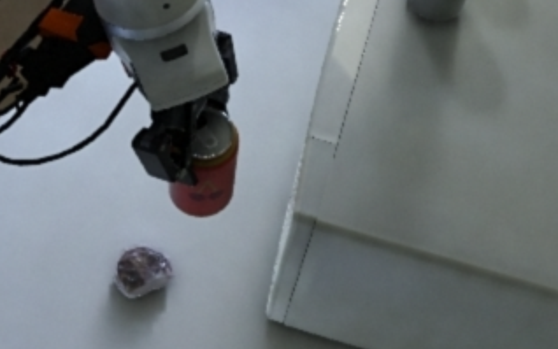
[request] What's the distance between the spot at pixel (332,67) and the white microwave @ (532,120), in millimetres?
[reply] 221
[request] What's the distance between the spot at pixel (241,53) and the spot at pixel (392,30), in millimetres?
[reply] 381
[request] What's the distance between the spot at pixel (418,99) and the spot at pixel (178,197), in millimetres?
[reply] 291
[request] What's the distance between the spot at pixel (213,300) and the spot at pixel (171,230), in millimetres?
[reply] 111
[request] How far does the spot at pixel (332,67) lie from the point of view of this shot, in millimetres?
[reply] 1154
